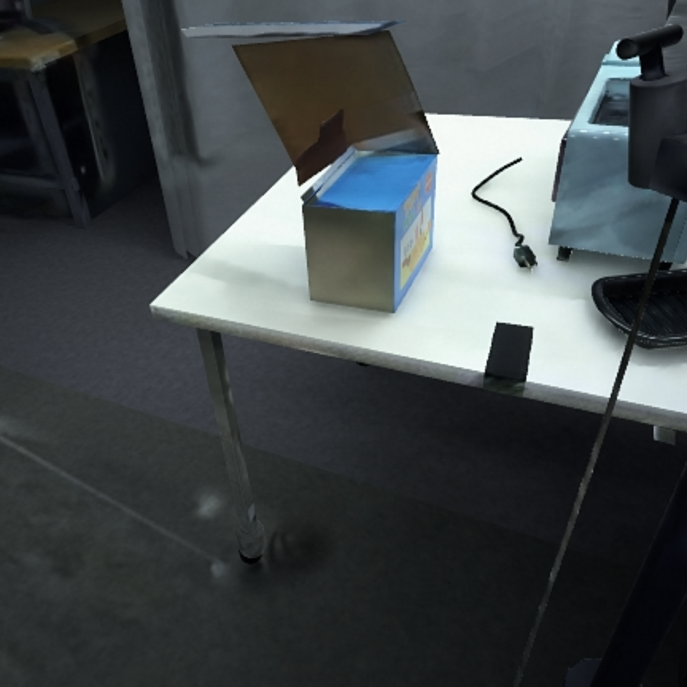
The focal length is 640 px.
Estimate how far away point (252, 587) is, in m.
1.460
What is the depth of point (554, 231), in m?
0.953
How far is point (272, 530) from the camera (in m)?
1.576
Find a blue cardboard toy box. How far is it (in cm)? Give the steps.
Pixel: (352, 247)
Edges: (291, 22), (414, 279)
Size in pixels = sqrt((414 - 291)^2 + (279 - 22)^2) = 285 px
Real size ≈ 42.1 cm
Depth = focal length * real size / size in pixels = 640 * 42.1 / 285 = 94.5 cm
